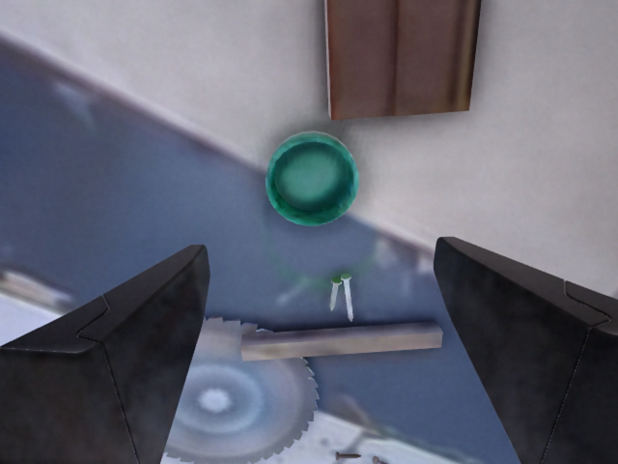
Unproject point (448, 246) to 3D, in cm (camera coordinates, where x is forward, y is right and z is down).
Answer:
(10.2, 3.5, 0.4)

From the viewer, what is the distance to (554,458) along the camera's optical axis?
70 mm

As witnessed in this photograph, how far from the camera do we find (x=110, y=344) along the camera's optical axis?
0.198ft

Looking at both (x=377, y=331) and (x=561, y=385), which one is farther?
(x=377, y=331)

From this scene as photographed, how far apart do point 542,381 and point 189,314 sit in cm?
7.2

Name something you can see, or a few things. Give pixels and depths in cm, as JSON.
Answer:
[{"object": "green bottle cap", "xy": [328, 172], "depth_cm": 17.4}, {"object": "wooden stick", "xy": [309, 338], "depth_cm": 20.6}]

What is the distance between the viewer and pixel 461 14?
137 millimetres

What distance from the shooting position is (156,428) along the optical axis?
0.077 m

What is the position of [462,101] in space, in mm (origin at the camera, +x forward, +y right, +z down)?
(150, 56, -48)

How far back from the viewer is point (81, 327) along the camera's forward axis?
0.207 ft

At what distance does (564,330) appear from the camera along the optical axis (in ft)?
0.215

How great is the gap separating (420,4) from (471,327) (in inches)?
4.18

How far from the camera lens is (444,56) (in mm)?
143

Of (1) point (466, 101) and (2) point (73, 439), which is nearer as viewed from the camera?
(2) point (73, 439)

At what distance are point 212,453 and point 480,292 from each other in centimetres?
23.0

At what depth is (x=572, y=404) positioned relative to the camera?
2.57 inches

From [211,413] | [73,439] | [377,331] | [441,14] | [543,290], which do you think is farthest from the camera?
[211,413]

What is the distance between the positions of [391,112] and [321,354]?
124 millimetres
